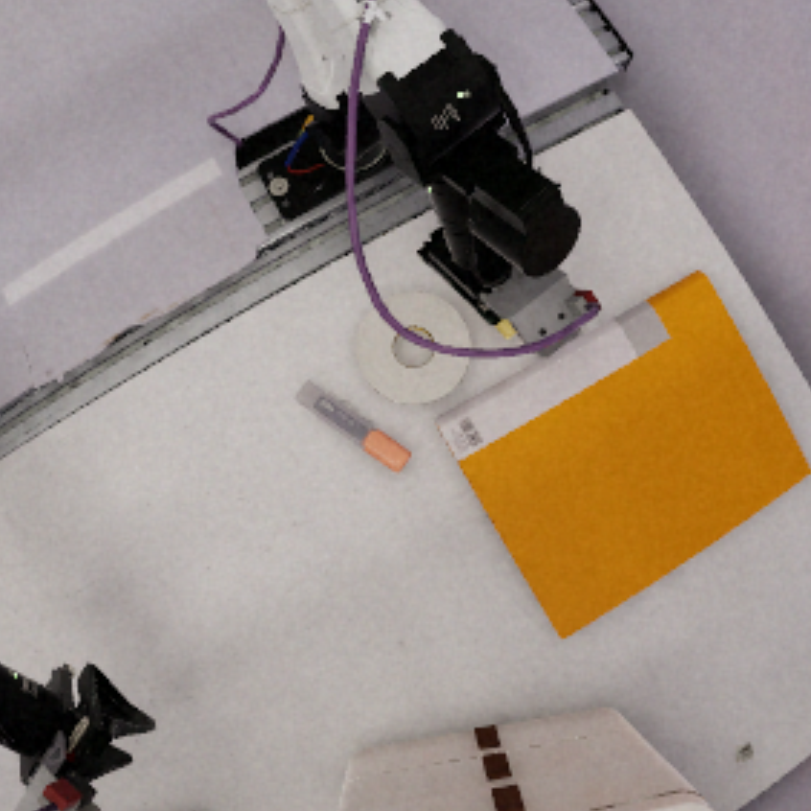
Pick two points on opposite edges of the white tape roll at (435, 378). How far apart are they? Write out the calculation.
Real size ~ 10.1 cm
Edges: (357, 340), (451, 390)
Size in the image = sqrt((451 - 357)**2 + (390 - 340)**2) = 106 px
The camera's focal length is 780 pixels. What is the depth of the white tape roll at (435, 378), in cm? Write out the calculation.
Distance from the camera = focal length * real size / size in the image = 780 * 10.1 / 106 = 74.3 cm
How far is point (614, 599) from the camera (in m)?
0.710
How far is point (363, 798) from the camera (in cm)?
53.5
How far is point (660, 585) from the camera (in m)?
0.722
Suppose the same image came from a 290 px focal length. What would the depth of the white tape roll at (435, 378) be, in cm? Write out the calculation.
Distance from the camera = focal length * real size / size in the image = 290 * 10.1 / 106 = 27.6 cm
